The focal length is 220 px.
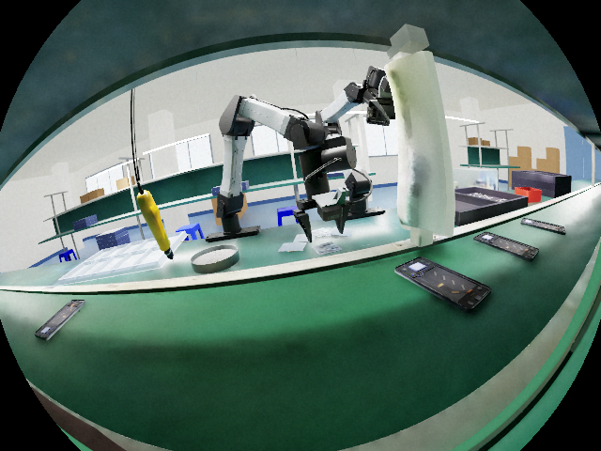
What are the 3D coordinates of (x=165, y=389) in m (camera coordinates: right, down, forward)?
(-0.158, 0.192, 0.167)

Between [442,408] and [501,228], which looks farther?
[501,228]

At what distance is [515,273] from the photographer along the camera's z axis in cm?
25.5

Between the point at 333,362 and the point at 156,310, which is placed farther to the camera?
the point at 156,310

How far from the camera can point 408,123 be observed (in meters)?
0.351

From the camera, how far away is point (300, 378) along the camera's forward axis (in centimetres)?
19.2

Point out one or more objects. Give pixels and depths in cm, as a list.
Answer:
- black rectangular slab (465, 296): 24.7 cm
- whitish wrapped post (408, 77): 31.2 cm
- pale rail (337, 260): 44.1 cm
- compartment tray (141, 259): 57.2 cm

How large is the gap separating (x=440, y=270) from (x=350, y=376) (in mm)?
267

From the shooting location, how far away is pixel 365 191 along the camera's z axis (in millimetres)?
727

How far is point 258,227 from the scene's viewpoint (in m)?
0.750

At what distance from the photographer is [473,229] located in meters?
0.463

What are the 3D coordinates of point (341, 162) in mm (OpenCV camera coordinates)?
(83, -128, 422)

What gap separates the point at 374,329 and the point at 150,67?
0.614 metres

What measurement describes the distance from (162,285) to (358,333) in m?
0.419

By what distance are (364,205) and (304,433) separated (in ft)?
2.319

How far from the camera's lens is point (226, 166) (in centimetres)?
62.9

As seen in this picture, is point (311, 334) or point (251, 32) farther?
point (251, 32)

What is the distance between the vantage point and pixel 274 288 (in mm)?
386
